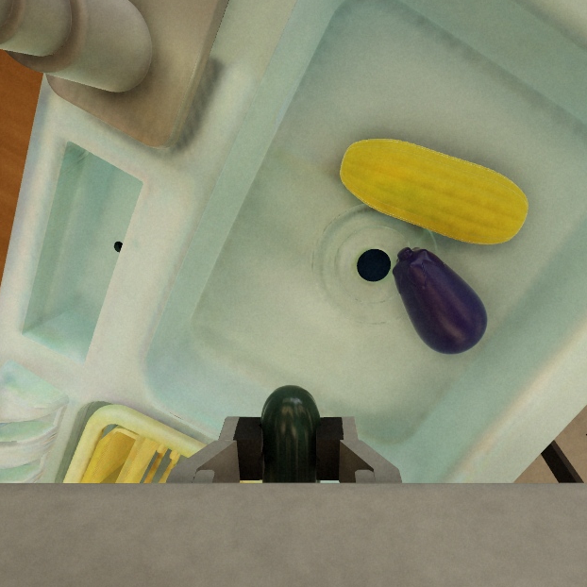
So is the yellow corn near 446,184 further from the camera than 30 centimetres, would you say?

No.

how about the purple eggplant near 441,324, is it farther than 10 centimetres from the camera

Yes.

The purple eggplant near 441,324 is how far from the surface at 30,555 in centimeters? Reply in plain English.

About 17.8 centimetres.

Depth check: is the surface at 332,521 in front of the surface at 439,319 from the camera's point of view?

Yes.

If I'm looking through this camera, how far away is the surface at 30,555 in centimeters? Reply in plain English.

It's about 9.5 centimetres away.

What distance is the surface at 485,255 from the camera at in centimeters? Reply in plain English.

Somewhere near 23.4 centimetres.

What is the depth value of the surface at 360,210 in centimeters? Reply in plain English.

Estimated at 23.7 centimetres.

How far back from the lens is the surface at 95,240 in centimeters? Reply in plain English.

I'd say 23.7 centimetres.

